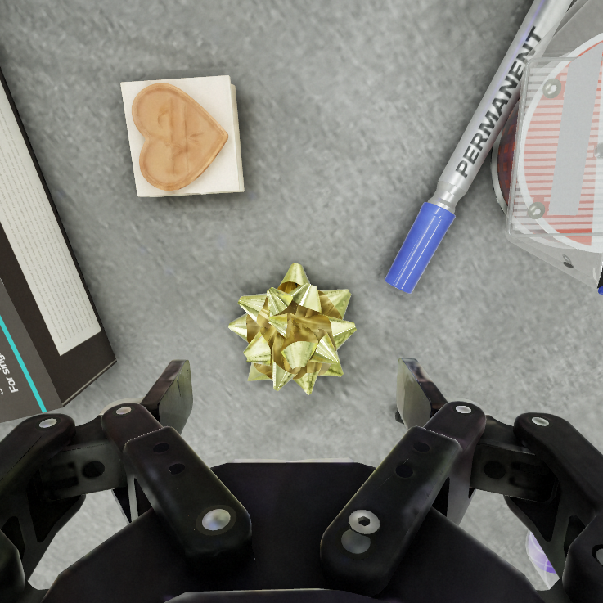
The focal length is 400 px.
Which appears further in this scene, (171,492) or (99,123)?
(99,123)

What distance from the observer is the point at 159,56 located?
0.197m

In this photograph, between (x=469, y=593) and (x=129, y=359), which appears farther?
(x=129, y=359)

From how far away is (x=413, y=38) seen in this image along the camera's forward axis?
0.198 metres

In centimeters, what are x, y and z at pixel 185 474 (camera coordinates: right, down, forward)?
(-2.4, 3.5, 8.0)

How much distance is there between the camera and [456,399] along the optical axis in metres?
0.130

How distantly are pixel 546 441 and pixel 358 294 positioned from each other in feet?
0.447

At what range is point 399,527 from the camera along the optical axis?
6.8 centimetres

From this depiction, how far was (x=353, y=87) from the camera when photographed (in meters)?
0.202

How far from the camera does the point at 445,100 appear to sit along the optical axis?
204 millimetres

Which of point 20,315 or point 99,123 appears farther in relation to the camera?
point 99,123

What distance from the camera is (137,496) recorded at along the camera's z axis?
0.296ft

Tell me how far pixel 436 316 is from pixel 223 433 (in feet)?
0.485

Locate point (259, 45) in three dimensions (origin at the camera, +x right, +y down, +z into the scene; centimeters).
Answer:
(-2.1, -12.7, 19.7)

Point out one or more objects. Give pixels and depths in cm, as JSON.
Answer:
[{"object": "gold bow", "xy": [305, 344], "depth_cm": 20.0}, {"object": "wooden stamp", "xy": [175, 154], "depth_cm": 18.6}]

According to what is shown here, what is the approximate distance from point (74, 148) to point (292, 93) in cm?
11.7

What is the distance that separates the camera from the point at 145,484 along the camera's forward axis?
8.0cm

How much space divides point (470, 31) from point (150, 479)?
234 millimetres
